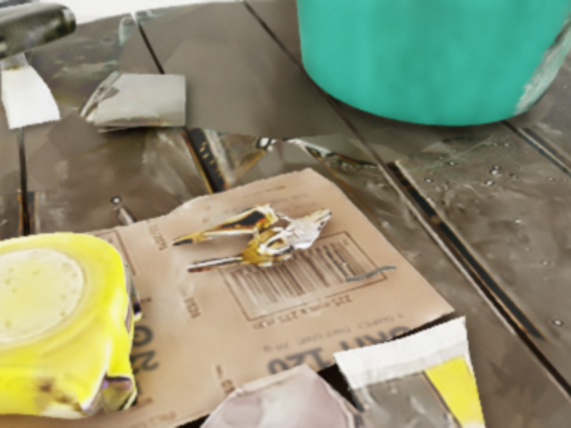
(1) Which is the far one, the torn wrapper at [426, 396] or the small grey slab at [153, 101]? Tell me briefly.
Solution: The small grey slab, I'd say.
(2) How far away from the viewer does pixel [164, 107] sit, in inches? Tell me briefly.
Solution: Maybe 15.9 inches.
(3) How far into the scene is pixel [428, 358], counting from the camera, in inches? Tell me briefly.
Solution: Pixel [428, 358] sits about 9.6 inches away.
(4) depth of pixel [143, 303] relative to pixel [411, 427], how much more
Measure in inches. Tell me briefly.
Solution: I'd say 1.7 inches.
(5) Looking at this photo, what's the depth of pixel [194, 314], in inches? Tell me briefly.
Solution: 10.0 inches or so.
(6) Could you work out the distance between pixel [411, 427] and the torn wrapper at [426, 396], in inches? Tell me briefly.
Solution: About 0.7 inches.
